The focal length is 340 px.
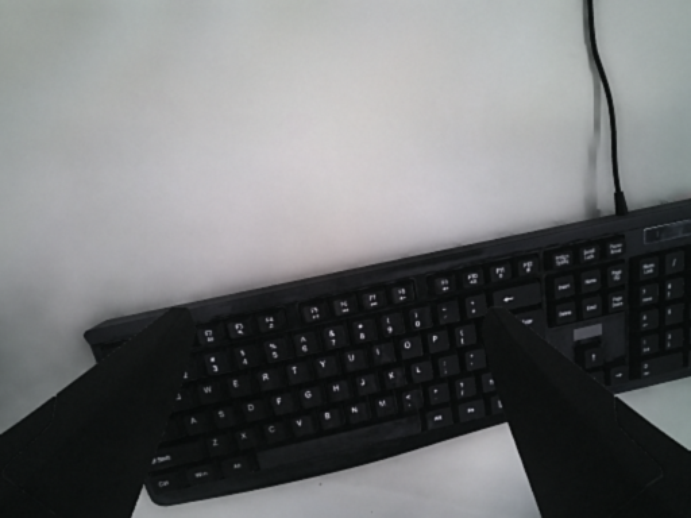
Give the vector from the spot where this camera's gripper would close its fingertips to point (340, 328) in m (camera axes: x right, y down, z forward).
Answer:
(-0.001, 0.027, 0.119)

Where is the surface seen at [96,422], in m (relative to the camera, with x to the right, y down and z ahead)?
(-0.048, 0.032, 0.067)

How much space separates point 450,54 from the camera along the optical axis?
0.227m

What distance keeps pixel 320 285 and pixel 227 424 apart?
0.112 metres

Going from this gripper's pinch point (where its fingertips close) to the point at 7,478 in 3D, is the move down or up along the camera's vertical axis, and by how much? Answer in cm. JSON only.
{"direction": "down", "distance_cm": 1.7}

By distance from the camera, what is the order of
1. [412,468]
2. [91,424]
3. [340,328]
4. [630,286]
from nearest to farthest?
[91,424], [340,328], [630,286], [412,468]

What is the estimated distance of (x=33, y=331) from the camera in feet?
0.754

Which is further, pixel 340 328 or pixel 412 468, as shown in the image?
pixel 412 468

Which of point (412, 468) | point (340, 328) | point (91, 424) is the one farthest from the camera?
point (412, 468)

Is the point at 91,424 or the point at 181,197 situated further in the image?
the point at 181,197

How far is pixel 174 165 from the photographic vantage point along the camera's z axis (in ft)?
0.729

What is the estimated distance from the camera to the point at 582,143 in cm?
24.4

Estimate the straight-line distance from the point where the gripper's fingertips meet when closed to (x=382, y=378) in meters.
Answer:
0.148

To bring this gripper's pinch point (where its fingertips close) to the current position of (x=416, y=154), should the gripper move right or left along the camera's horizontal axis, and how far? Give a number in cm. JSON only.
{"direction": "right", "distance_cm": 5.0}

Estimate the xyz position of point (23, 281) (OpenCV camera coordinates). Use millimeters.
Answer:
(-210, 15, 225)

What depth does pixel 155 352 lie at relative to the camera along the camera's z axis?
3.27 inches

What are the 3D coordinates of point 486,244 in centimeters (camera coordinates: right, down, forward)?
(9.4, -0.9, 23.0)

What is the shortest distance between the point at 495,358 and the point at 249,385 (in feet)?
0.571

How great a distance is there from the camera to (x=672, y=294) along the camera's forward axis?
0.790 feet

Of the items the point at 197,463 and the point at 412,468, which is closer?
the point at 197,463

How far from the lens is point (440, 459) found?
0.272 meters

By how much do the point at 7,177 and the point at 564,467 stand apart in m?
0.308

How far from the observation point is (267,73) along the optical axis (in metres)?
0.219

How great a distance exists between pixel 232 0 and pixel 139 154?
0.365ft

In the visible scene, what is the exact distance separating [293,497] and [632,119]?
1.230 ft

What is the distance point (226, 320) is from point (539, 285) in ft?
0.685

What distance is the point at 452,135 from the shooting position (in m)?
0.235
